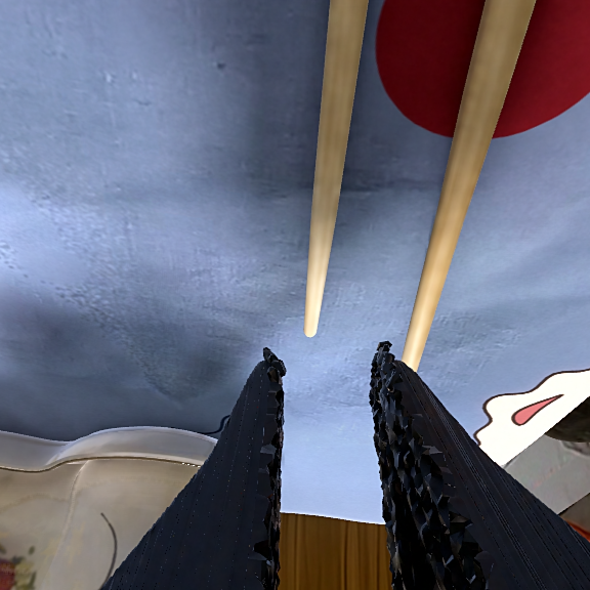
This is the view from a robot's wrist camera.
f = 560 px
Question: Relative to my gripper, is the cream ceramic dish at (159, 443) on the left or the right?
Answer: left

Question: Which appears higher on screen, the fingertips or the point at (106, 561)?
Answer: the fingertips

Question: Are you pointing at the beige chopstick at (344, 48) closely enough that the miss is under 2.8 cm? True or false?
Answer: false

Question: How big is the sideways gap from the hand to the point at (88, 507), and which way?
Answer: left: 8.1 cm

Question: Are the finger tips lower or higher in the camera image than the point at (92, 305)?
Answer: lower

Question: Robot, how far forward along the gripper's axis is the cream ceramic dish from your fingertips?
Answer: about 5.4 cm

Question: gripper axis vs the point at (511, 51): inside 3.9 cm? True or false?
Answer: false

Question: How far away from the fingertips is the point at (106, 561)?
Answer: about 12.7 cm

